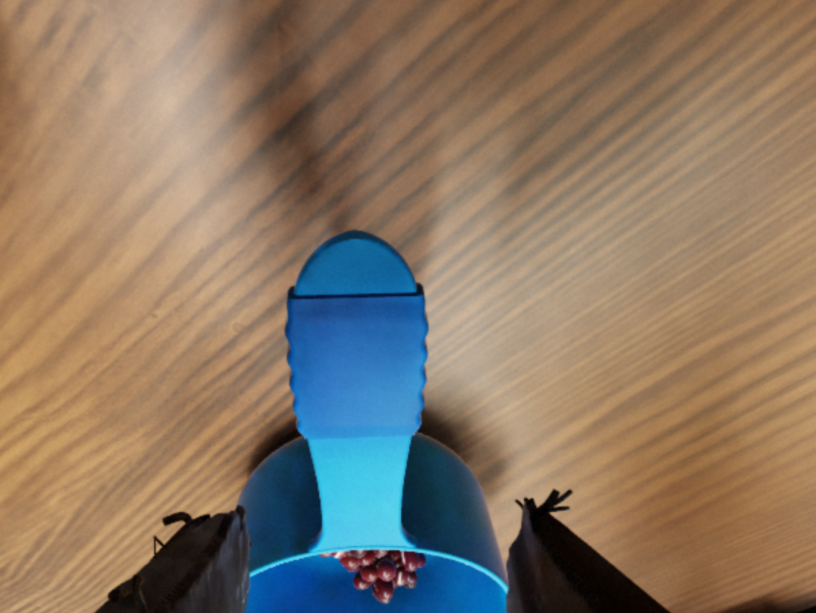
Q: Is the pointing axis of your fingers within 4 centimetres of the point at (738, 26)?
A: nope
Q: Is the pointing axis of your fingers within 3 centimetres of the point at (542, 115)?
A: nope
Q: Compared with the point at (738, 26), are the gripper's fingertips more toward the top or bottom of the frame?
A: bottom
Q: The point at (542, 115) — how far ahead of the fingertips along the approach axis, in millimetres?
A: 65 millimetres
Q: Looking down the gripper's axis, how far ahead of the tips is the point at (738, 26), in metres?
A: 0.061 metres
